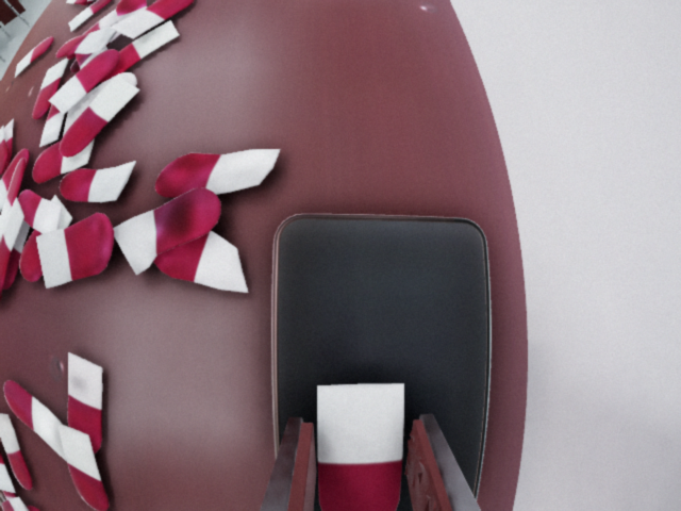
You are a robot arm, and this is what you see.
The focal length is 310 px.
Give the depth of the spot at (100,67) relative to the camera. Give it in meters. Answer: About 0.120m
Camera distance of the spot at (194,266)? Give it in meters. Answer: About 0.111m
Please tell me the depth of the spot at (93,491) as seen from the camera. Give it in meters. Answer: About 0.087m
